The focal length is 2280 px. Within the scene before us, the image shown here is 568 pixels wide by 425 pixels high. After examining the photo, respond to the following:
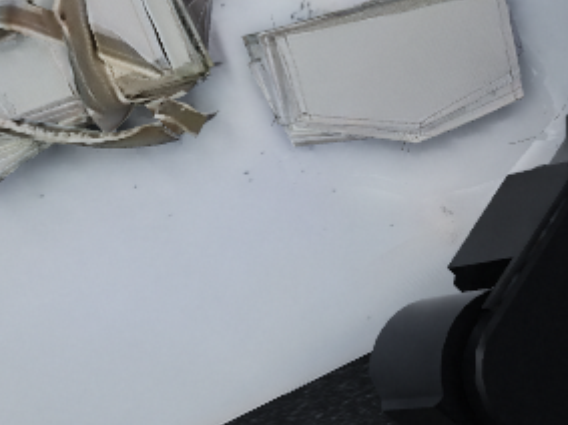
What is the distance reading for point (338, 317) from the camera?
5.348 ft

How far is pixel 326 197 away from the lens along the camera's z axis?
1.64 meters

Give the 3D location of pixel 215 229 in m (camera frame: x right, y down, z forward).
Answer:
(-0.049, 0.012, 1.628)

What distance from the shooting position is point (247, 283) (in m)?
1.63

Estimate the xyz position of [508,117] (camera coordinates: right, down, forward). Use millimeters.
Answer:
(162, -69, 1648)

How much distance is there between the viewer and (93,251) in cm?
162.1

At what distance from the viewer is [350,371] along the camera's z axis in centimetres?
250.0

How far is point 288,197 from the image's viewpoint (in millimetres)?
1633

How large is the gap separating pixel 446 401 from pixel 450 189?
38.5 cm

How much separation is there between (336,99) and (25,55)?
0.22 meters

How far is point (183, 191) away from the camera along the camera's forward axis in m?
1.63

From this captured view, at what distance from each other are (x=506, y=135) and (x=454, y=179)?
5.0 centimetres

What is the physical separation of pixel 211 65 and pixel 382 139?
13.5 centimetres

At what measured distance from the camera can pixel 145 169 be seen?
5.340 ft

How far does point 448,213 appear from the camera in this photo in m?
1.64

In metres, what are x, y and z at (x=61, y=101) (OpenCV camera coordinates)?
(-0.154, -0.077, 1.577)

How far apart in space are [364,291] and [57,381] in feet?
0.75

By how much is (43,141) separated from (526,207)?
0.40 metres
